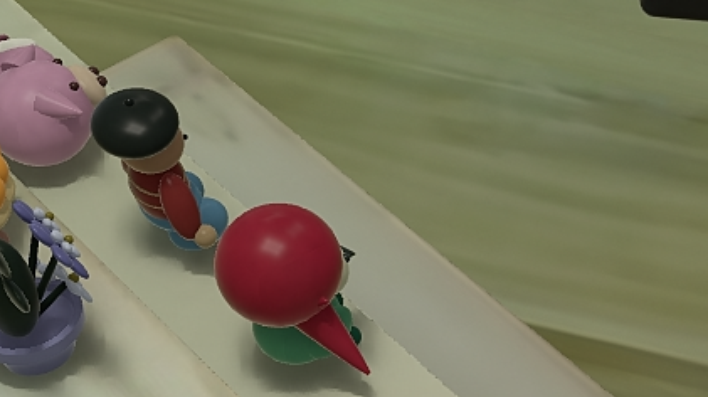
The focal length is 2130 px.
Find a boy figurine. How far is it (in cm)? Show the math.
Position in the image: (145, 120)
Endpoints: (114, 92), (213, 244)
Apparent span = sqrt((213 - 114)**2 + (244 - 92)**2) = 181 px
Actual span ~ 5.2 cm
Depth = focal length * actual span / apparent span = 2130 * 5.2 / 181 = 61.2 cm
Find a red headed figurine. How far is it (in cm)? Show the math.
Position in the image: (301, 290)
Endpoints: (227, 301), (344, 285)
Apparent span = sqrt((344 - 227)**2 + (301 - 285)**2) = 118 px
Actual span ~ 3.3 cm
Depth = focal length * actual span / apparent span = 2130 * 3.3 / 118 = 59.6 cm
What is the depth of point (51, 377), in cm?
52.8
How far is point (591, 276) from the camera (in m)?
0.782
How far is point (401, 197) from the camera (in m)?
0.818
